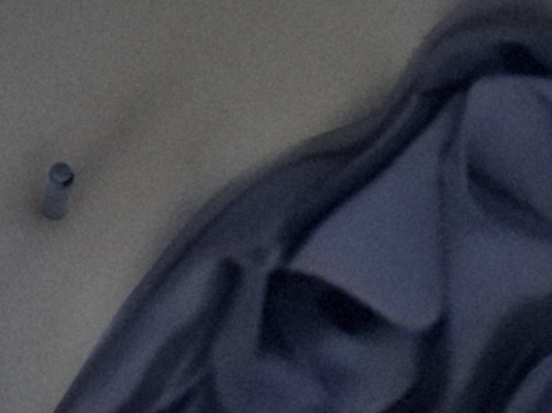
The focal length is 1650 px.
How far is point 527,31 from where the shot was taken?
30.84 inches

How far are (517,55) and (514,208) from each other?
0.077 metres

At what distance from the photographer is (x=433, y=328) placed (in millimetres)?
722

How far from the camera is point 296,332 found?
0.711 m

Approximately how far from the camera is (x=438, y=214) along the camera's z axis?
743mm

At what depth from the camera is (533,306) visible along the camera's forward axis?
719mm

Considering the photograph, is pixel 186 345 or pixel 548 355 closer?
pixel 548 355

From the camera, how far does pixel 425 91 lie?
76.7cm

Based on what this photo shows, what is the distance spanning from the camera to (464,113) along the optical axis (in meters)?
0.758

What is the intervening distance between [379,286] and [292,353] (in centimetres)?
5.0

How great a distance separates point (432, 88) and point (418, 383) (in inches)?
5.67

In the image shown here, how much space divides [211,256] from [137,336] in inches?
1.91

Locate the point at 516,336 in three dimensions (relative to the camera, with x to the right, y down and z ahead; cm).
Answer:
(10.3, 5.6, 70.5)

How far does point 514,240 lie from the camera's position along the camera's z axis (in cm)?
73.8

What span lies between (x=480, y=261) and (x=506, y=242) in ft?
0.051

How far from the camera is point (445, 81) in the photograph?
766 millimetres

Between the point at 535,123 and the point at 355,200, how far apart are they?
93 mm

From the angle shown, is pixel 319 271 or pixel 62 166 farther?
pixel 319 271

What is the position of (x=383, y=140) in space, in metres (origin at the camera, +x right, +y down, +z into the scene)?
(0.050, -0.031, 0.761)

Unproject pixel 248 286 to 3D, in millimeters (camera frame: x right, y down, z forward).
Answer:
(-12, 35, 723)
